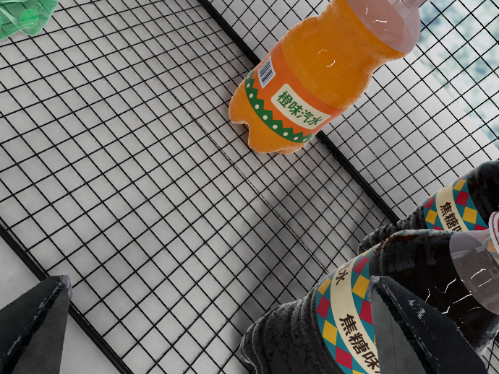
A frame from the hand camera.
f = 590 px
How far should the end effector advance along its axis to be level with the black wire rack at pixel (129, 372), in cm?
6.8 cm.
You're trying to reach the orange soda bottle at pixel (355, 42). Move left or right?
Right.
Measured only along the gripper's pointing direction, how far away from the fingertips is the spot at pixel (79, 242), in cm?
12.0 cm.
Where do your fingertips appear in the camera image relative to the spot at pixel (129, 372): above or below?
Above.
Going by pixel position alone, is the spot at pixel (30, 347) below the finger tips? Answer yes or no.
Yes.
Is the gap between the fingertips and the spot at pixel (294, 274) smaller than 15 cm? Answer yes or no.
No.
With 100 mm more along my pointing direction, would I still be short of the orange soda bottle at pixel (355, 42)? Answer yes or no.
Yes.
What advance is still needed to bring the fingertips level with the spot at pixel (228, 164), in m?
0.221 m.
